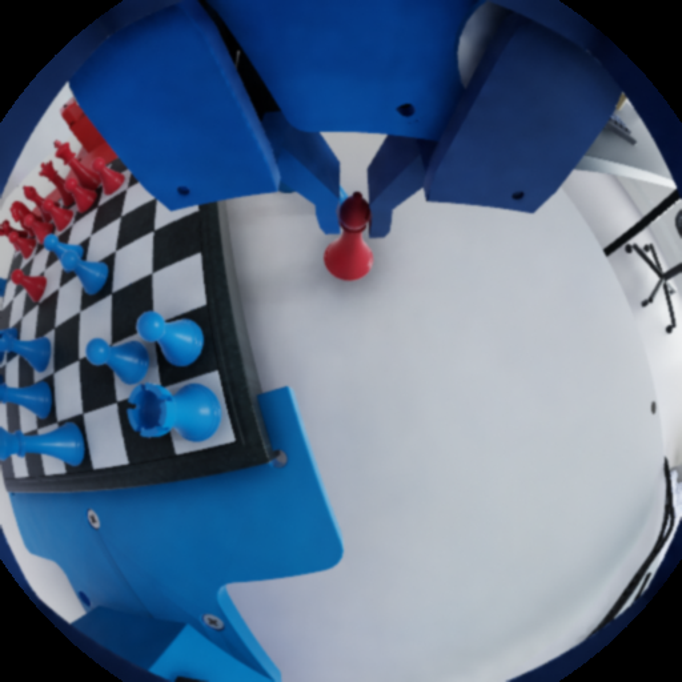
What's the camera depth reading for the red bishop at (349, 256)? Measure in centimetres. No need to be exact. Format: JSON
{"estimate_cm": 8}

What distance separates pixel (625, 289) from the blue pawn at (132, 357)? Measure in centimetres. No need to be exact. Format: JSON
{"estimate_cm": 185}

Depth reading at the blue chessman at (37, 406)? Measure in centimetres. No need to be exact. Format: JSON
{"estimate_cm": 6}

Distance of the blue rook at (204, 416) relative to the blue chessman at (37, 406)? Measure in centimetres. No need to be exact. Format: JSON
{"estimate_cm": 9}

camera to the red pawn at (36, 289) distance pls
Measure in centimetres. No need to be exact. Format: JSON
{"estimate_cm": 8}

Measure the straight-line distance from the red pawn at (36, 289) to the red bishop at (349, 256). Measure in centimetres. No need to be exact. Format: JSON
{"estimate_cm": 16}

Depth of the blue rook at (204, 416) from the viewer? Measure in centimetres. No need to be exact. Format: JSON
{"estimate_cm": 7}

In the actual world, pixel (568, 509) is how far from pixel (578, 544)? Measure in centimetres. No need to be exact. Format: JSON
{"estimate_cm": 3}

